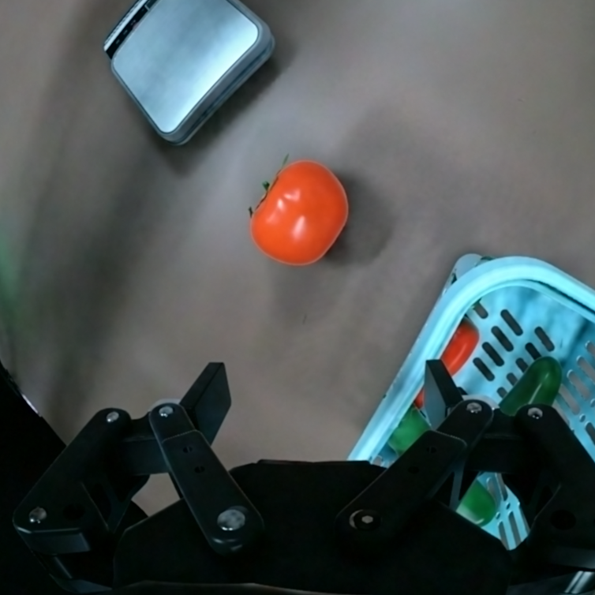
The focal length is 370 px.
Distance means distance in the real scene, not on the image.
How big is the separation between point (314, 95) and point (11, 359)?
0.732 metres

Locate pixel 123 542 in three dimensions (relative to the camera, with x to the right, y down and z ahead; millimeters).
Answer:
(-39, 52, 61)

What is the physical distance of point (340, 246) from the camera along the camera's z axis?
0.336 m

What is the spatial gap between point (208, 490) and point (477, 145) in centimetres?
31.8

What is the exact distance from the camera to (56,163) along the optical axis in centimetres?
42.0

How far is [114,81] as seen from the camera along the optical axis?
1.184ft

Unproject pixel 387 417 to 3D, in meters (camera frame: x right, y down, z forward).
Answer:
(0.050, 0.068, 0.197)

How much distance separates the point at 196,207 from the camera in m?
0.369

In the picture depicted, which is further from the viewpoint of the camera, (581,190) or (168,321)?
(168,321)

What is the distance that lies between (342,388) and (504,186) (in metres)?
0.255

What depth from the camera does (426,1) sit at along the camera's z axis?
0.246 metres

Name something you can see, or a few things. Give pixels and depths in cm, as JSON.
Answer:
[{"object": "blue shopping basket", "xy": [548, 299], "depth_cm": 28.5}, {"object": "tomato", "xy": [286, 215], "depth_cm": 24.8}, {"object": "scale", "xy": [214, 51], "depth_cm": 28.0}]

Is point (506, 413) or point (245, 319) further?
point (245, 319)

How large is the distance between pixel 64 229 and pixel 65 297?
101 mm

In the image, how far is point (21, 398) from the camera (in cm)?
60.9

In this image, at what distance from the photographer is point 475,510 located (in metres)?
0.278

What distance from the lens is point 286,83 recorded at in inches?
12.10

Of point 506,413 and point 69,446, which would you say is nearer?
point 69,446
